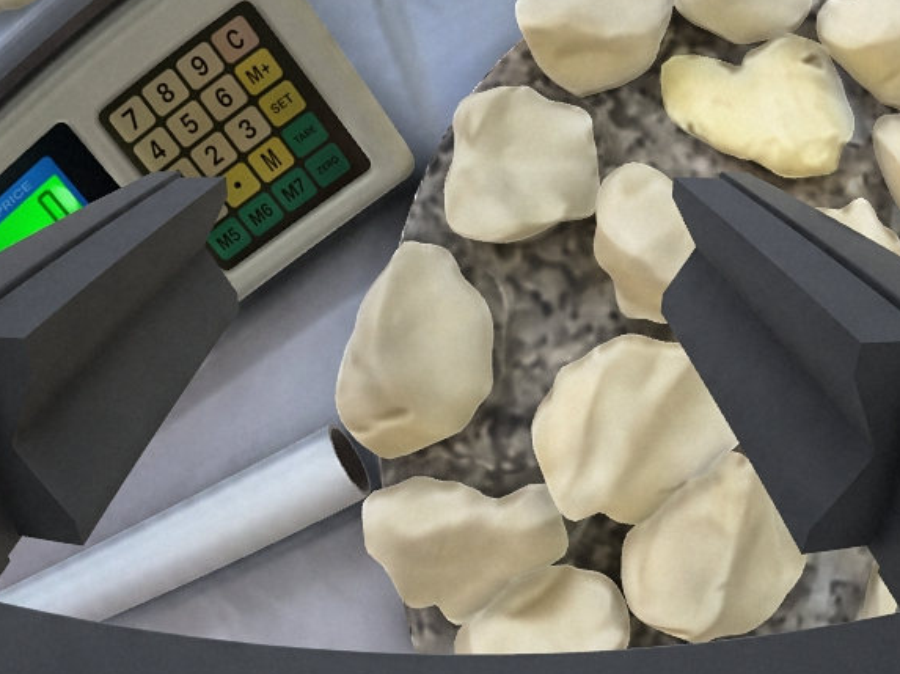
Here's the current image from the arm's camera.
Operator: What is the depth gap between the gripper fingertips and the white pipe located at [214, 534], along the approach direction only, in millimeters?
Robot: Close to 73 mm.
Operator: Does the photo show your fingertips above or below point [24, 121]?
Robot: The fingertips appear below point [24, 121] in the photo.
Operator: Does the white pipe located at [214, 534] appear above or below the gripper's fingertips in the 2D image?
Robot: In the 2D image, the white pipe located at [214, 534] is below the gripper's fingertips.
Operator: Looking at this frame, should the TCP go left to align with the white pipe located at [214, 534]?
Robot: Yes.
